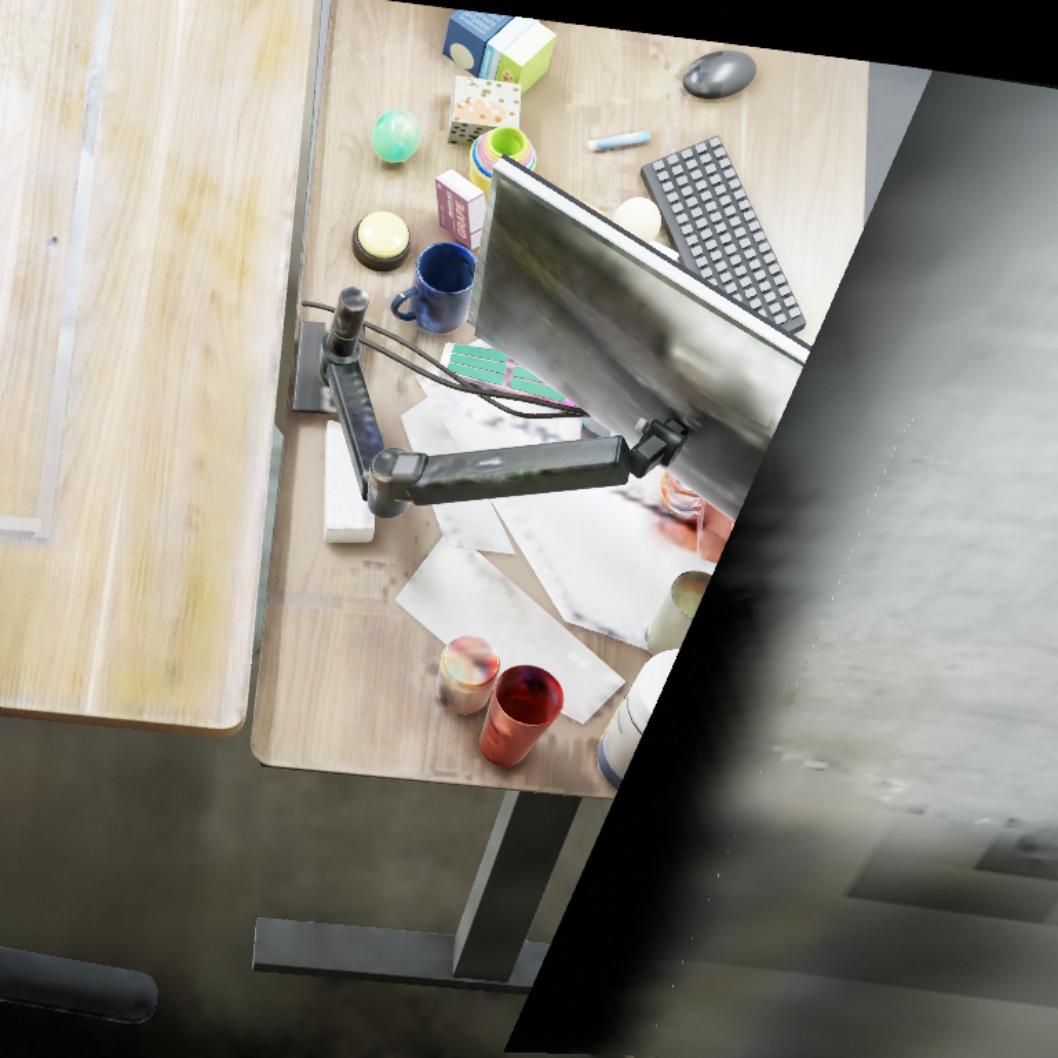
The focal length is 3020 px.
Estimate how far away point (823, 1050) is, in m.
4.21
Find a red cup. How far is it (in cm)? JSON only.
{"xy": [518, 686], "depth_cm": 352.1}
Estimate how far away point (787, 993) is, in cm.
404.3
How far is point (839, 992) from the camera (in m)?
4.02
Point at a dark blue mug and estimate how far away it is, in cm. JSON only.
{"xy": [430, 312], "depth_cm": 380.9}
